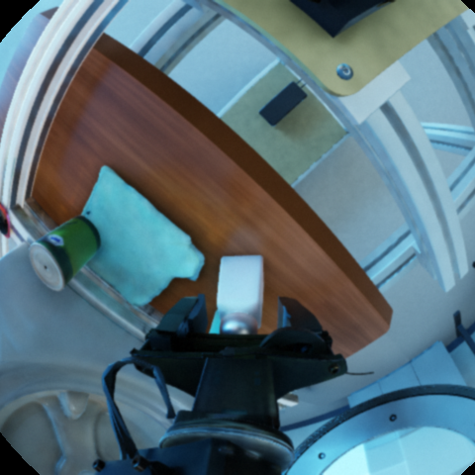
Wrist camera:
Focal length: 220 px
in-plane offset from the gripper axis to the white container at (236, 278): left 0.2 inches / up 0.8 inches
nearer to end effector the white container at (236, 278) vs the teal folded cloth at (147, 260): the white container
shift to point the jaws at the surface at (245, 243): right 0.1 inches / up 1.7 inches
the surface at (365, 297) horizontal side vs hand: right
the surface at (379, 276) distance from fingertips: 6.6 inches
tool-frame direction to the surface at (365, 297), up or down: down
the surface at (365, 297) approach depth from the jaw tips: 2.3 inches
